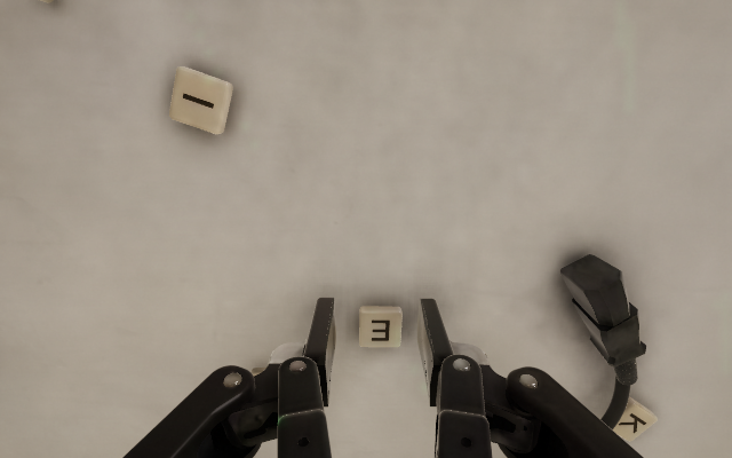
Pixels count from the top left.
Is the gripper lined up with the spot at 238,22 to within 5cm?
A. No B. Yes
Answer:
A
how far sideways is the spot at 89,251 from the tool tip
A. left: 12cm B. right: 12cm
Answer:
A
Tool frame: the spot at 66,140's up/down offset from the tool axis?
A. down: 7cm B. up: 7cm
Answer:
B
